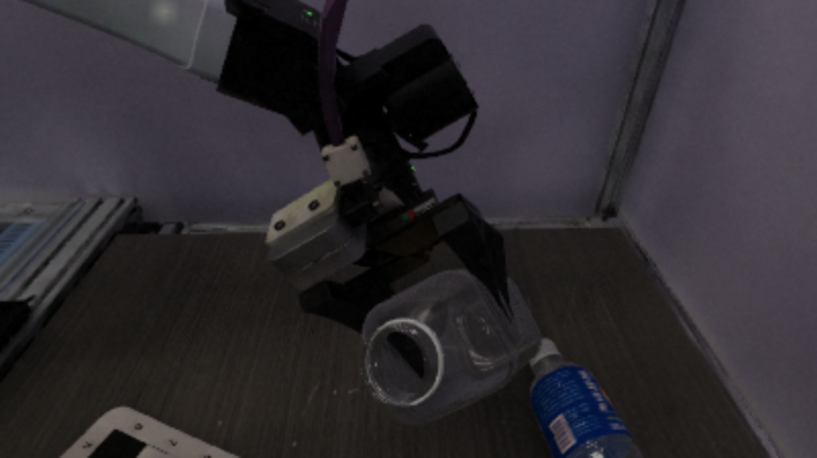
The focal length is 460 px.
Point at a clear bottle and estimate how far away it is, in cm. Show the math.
Position in the image: (485, 342)
Edges: (415, 285), (474, 402)
Span in the image = √((474 − 415)² + (402 − 285)²) = 131 px
Real span ≈ 7.1 cm
Distance from the camera = focal length × real span ÷ span in the image = 460 × 7.1 ÷ 131 = 24.9 cm
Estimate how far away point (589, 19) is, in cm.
59.3
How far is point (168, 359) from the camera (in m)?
0.460
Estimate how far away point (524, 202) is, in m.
0.755
